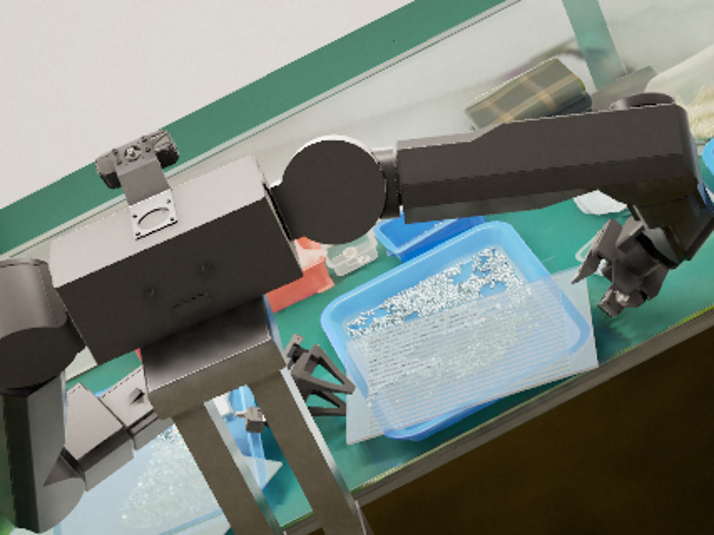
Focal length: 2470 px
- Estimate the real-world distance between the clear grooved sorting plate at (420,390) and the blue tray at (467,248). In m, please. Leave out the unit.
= 0.33
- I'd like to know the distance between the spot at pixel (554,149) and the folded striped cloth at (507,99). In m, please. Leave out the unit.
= 0.77
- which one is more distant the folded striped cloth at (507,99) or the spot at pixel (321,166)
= folded striped cloth at (507,99)
